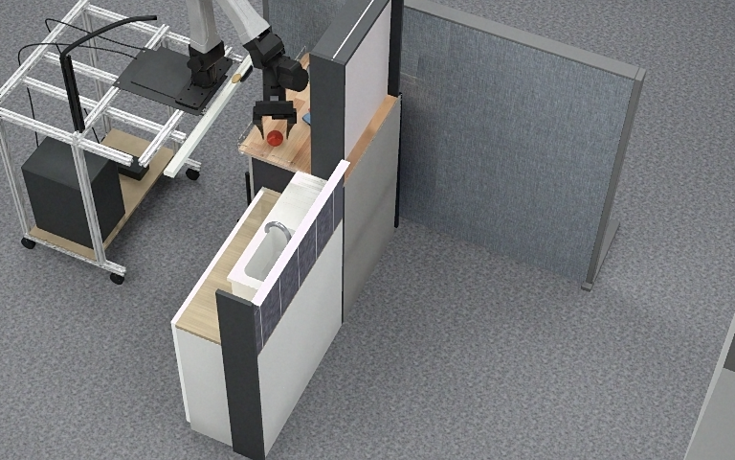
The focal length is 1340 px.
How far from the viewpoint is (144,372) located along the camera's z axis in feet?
12.058

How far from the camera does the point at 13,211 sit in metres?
4.025

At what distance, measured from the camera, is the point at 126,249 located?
12.933 ft

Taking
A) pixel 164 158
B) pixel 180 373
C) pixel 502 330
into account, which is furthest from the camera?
pixel 164 158

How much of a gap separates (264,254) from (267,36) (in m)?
0.522

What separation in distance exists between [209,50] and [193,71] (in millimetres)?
107

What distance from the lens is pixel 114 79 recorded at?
355.9 centimetres

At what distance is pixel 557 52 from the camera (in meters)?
3.299

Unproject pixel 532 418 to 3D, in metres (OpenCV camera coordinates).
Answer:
(0.443, 0.505, 3.609)

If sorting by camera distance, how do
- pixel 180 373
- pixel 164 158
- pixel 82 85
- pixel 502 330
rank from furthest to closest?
pixel 82 85 → pixel 164 158 → pixel 502 330 → pixel 180 373

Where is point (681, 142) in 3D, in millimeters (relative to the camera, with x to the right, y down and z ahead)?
(997, -278, 4260)

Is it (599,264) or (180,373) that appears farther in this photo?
(599,264)

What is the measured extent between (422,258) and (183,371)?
0.902m

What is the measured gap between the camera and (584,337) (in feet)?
12.395

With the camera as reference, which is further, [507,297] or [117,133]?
[117,133]

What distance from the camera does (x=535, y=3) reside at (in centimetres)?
466.2

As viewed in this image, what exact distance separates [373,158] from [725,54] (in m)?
1.616

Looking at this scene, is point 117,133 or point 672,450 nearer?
point 672,450

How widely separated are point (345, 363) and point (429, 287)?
1.172ft

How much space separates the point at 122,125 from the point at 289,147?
1041 millimetres

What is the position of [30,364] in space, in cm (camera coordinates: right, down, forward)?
(-92.4, 36.8, 368.3)

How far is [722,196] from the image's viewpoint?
4119 millimetres

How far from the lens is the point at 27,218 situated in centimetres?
382.9
